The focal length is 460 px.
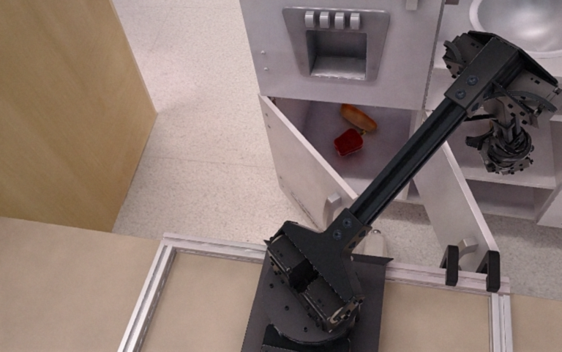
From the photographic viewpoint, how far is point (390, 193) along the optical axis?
1.309ft

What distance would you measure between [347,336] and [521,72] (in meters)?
0.311

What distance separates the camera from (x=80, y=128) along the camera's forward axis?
3.129 ft

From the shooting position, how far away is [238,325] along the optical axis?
561 mm

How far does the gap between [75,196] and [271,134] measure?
1.486 feet

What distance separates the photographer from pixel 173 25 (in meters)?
1.514

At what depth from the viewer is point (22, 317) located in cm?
60.5

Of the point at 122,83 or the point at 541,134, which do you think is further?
the point at 122,83

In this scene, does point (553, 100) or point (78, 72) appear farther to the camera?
point (78, 72)

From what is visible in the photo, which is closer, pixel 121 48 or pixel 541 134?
pixel 541 134

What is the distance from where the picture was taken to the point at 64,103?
900 millimetres

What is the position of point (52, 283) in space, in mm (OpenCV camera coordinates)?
(-316, 148, 629)

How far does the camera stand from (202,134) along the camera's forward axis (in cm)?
122.9

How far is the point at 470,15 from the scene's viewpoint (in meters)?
0.649

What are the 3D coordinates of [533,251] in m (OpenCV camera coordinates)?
(0.519, 0.156, 0.937)

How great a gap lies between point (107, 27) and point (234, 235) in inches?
21.80

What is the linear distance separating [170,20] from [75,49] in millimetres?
661
